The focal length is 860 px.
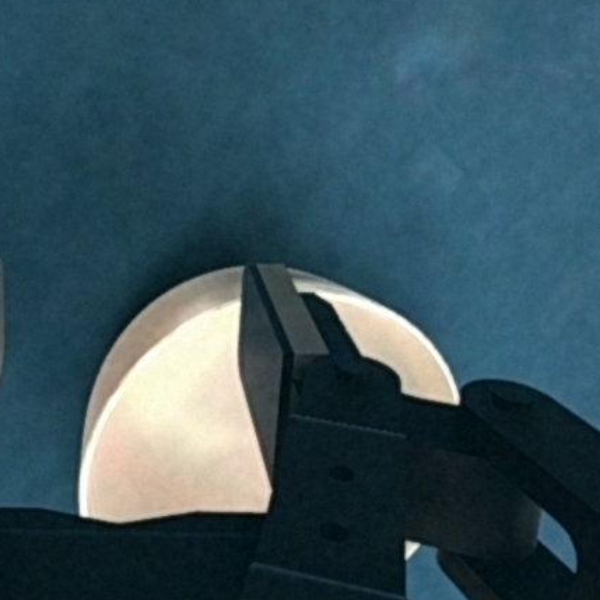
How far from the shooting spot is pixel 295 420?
9.6 centimetres

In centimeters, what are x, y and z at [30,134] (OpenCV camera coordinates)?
(-8.0, -4.9, 24.3)

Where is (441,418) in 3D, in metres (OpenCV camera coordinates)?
(0.017, 0.015, 0.120)

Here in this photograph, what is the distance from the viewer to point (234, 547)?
0.279 feet

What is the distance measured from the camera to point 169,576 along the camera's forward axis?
80 mm

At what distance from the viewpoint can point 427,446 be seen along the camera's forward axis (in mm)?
113

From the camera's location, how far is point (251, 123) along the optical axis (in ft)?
0.881

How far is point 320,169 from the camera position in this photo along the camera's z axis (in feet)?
0.935

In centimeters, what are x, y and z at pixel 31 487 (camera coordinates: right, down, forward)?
(-9.3, 6.5, 29.6)

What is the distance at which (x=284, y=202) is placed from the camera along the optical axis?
0.935 feet

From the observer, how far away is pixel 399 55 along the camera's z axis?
27.8 cm

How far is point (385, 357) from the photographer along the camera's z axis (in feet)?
0.965
